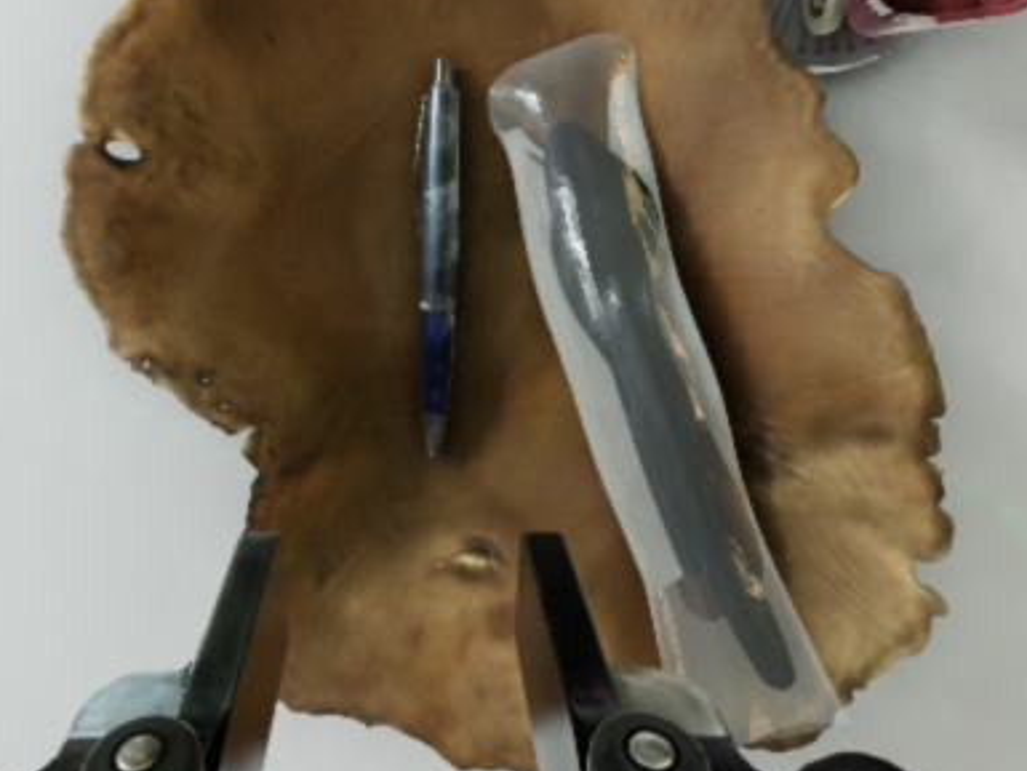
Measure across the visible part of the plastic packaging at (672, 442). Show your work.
Actual size ≈ 22.0 cm
Endpoints: (547, 50), (768, 740)
Apparent size = √((768 - 547)² + (740 - 50)²) = 725 px
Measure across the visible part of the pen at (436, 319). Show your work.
Actual size ≈ 13.6 cm
Endpoints: (436, 62), (436, 458)
Apparent size = 458 - 62 = 396 px
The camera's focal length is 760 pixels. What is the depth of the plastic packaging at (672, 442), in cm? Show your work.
Depth = focal length × actual size / apparent size = 760 × 22.0 / 725 = 23.1 cm
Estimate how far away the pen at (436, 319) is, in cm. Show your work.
Depth = focal length × actual size / apparent size = 760 × 13.6 / 396 = 26.1 cm
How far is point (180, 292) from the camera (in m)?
0.246
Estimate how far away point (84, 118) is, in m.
0.234
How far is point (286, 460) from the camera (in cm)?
24.4
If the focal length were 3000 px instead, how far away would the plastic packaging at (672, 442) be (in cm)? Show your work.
Depth = focal length × actual size / apparent size = 3000 × 22.0 / 725 = 91.0 cm
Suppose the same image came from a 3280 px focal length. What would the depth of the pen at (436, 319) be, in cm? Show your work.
Depth = focal length × actual size / apparent size = 3280 × 13.6 / 396 = 112.6 cm
